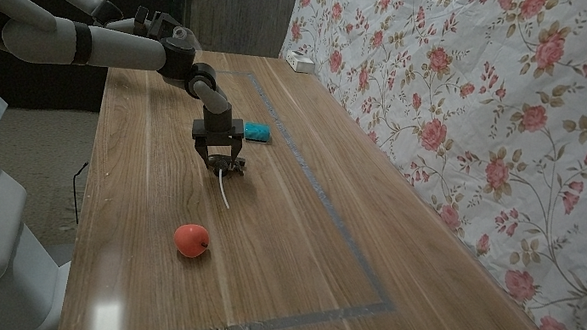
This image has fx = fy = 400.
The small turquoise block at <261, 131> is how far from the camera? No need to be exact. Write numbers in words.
One hundred four centimetres
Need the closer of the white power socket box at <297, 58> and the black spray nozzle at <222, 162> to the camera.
The black spray nozzle
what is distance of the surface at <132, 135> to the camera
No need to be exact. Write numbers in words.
Ninety-seven centimetres
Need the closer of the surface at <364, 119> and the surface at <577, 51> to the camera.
The surface at <577, 51>
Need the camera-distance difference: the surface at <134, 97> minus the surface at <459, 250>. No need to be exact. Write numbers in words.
Thirty-one centimetres
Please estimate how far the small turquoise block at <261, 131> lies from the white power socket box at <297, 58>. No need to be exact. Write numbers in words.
Sixty-six centimetres
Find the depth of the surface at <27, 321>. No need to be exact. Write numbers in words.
One hundred one centimetres
